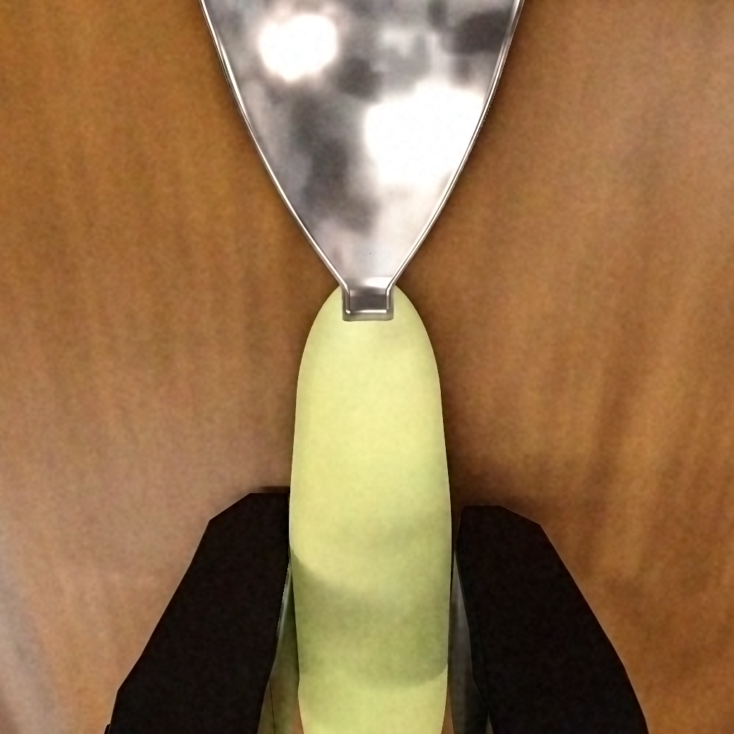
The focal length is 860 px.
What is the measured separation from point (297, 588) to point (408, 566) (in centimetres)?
1.7

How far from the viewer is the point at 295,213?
9.1 cm

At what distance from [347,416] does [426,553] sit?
23 millimetres

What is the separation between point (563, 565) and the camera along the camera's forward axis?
11.0cm

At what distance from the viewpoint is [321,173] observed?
0.09 metres

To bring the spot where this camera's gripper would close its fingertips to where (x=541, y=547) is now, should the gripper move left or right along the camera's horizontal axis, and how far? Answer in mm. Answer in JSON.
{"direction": "right", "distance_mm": 22}

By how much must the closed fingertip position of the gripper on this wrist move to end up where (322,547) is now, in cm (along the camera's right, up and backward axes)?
(-0.6, 0.6, 2.0)

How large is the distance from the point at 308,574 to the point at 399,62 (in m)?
0.06

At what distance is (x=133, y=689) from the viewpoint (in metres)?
0.09

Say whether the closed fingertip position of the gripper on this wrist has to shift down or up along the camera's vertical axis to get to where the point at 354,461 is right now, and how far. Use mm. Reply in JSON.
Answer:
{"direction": "up", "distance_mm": 18}

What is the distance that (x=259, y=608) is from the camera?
10.4 cm

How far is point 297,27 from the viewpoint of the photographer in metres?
0.09

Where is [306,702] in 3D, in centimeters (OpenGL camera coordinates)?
(-0.9, -4.9, -12.7)

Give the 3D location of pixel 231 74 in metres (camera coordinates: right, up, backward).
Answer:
(-0.013, 0.029, -0.085)

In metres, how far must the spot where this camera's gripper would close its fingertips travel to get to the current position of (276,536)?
0.02

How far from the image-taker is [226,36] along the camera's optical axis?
83mm

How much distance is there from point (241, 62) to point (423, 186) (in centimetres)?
2.2

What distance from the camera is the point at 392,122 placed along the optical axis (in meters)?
0.09

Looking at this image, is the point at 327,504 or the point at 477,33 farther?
the point at 327,504

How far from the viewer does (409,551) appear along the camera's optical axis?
109mm

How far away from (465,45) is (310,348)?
36 millimetres

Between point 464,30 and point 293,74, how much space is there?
0.02m

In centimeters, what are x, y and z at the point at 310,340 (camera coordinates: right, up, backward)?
(-0.7, 0.3, -9.9)
